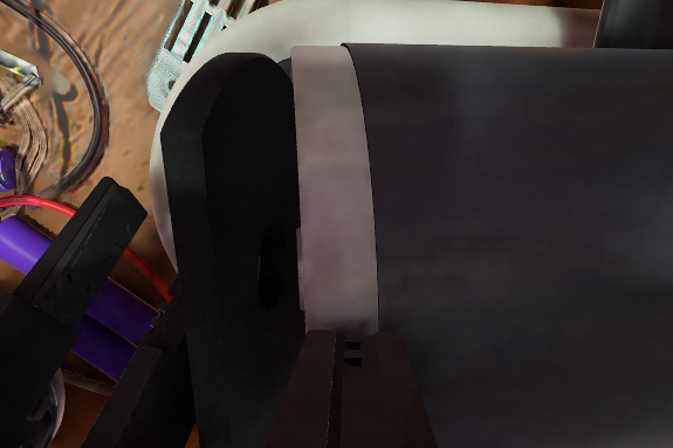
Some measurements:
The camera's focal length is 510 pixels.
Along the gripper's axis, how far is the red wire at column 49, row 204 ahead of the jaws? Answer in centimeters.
13.9 cm
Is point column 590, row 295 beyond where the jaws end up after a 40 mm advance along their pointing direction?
No
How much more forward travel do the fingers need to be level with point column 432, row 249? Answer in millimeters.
14 mm
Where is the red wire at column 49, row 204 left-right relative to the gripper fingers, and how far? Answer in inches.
Left by 4.7 in
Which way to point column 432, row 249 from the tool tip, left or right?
Right
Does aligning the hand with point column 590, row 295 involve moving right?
Yes
